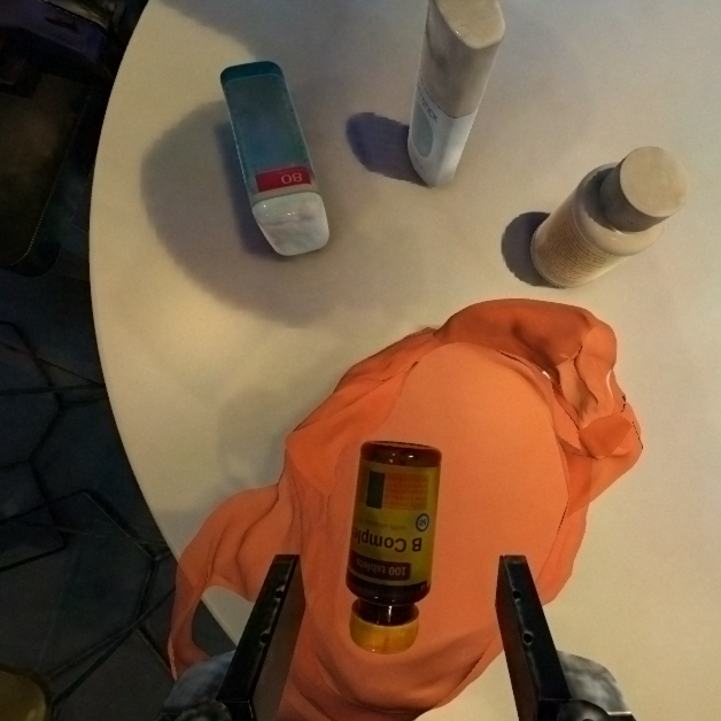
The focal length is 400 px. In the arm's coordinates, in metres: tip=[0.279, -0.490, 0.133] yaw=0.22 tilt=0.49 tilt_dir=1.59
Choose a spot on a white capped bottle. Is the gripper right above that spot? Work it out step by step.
White capped bottle: pixel (592, 240)
Where the gripper would land: (387, 498)
Gap right in the picture ≈ 0.115 m
Gap up in the picture ≈ 0.145 m
Picture right, in the arm's axes = (cos(yaw), sin(yaw)) = (cos(0.22), sin(0.22)) = (0.976, 0.218)
Picture up, in the arm's axes = (-sin(yaw), cos(yaw)) = (-0.218, 0.976)
Move = gap right × picture right + gap up × picture up = 0.115 × (0.976, 0.218) + 0.145 × (-0.218, 0.976) = (0.081, 0.167) m
Target = tip + move = (0.279, -0.490) + (0.081, 0.167) = (0.360, -0.323) m
Length of the move = √(0.081² + 0.167²) = 0.186 m
Lined up (within 0.02 m)? 0.186 ≥ 0.02, so no
